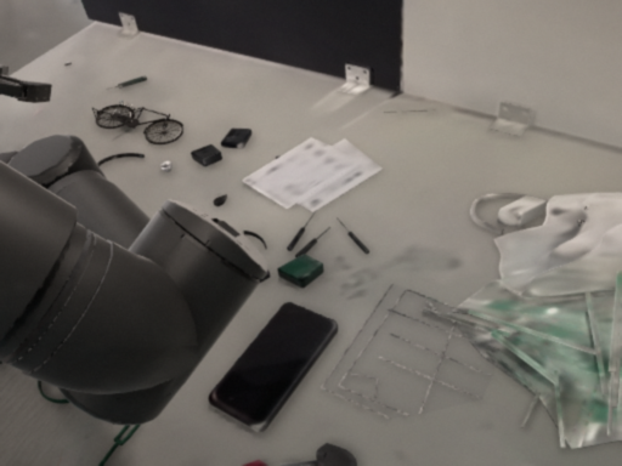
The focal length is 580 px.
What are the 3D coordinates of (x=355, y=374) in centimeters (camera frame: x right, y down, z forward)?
(5.0, 16.0, 65.4)

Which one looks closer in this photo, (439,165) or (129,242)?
(129,242)

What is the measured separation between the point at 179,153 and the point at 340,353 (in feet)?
1.582

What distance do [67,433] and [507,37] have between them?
31.26 inches

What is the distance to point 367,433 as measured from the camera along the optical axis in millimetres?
608

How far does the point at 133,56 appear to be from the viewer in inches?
48.44

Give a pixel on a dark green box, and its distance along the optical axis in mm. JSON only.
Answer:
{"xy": [300, 268], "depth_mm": 746}

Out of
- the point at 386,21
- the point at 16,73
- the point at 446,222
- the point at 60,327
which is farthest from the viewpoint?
the point at 16,73

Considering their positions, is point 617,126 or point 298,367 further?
point 617,126

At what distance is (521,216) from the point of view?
0.769 meters

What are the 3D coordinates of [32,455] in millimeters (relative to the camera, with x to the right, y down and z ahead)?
(-303, 242, 628)

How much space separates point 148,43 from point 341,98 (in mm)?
498

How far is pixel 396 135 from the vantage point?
3.131 ft

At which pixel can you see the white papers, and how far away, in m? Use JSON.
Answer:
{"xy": [284, 185], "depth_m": 0.887}

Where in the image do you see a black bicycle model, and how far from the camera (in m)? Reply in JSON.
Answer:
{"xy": [126, 121], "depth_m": 1.029}

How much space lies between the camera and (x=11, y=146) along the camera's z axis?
1.042 meters

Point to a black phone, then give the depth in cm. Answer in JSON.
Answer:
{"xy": [256, 409], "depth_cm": 62.6}

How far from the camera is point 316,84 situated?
1.085m

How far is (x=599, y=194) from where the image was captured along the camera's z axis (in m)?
0.759

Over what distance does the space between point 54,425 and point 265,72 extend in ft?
2.446

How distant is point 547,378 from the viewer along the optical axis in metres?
0.614
